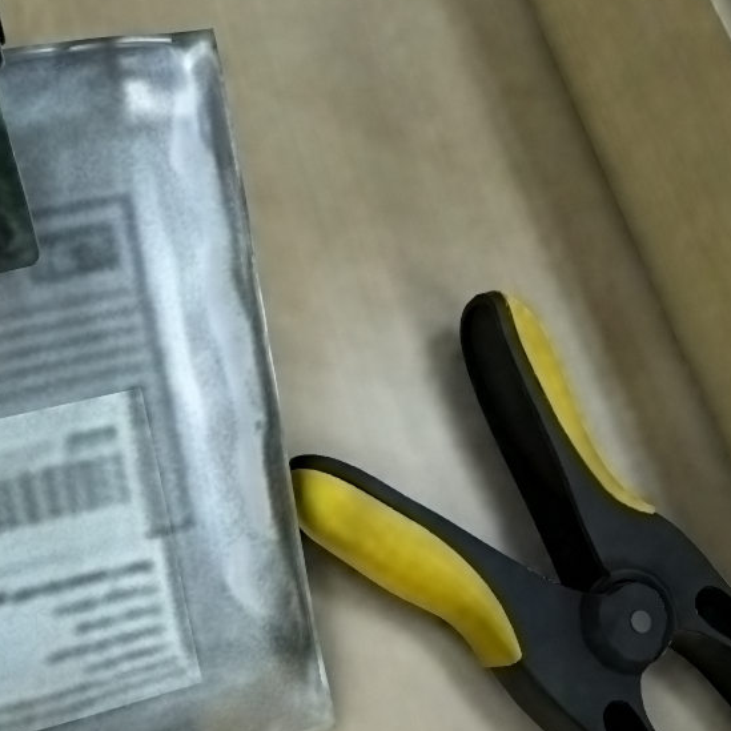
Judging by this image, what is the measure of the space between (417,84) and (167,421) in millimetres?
176

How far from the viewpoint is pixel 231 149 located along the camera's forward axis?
0.24 m

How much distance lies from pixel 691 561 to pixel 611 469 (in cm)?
4.3

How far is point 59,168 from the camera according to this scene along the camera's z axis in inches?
8.69

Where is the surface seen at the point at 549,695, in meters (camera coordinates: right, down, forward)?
(0.047, 0.085, 0.271)

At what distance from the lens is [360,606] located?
0.29m

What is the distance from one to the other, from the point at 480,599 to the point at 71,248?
0.459 ft

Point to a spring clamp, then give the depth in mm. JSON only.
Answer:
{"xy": [613, 635], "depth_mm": 274}

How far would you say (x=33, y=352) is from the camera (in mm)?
226

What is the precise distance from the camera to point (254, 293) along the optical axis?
251 millimetres

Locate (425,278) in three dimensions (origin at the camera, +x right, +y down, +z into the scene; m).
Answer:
(0.019, -0.029, 0.331)

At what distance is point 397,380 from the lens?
318 mm

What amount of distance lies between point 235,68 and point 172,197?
0.416 feet

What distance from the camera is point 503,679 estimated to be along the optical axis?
0.29 metres

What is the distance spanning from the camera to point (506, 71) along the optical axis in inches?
14.42
